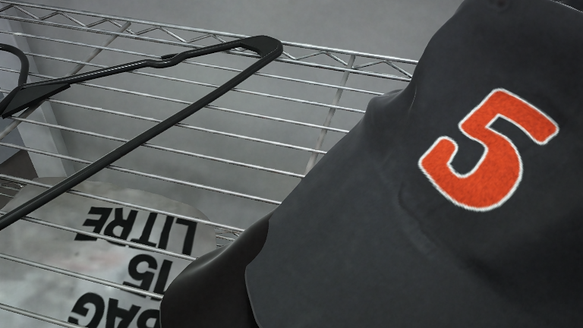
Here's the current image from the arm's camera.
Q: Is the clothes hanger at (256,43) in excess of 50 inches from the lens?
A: no
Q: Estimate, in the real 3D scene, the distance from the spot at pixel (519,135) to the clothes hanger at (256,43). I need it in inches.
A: around 13.6 inches
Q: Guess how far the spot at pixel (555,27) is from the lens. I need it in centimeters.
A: around 19.2 centimeters
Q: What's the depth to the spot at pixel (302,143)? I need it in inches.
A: around 36.5 inches
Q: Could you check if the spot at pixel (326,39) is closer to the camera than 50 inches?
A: yes
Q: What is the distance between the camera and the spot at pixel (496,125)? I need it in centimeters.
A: around 20.1 centimeters
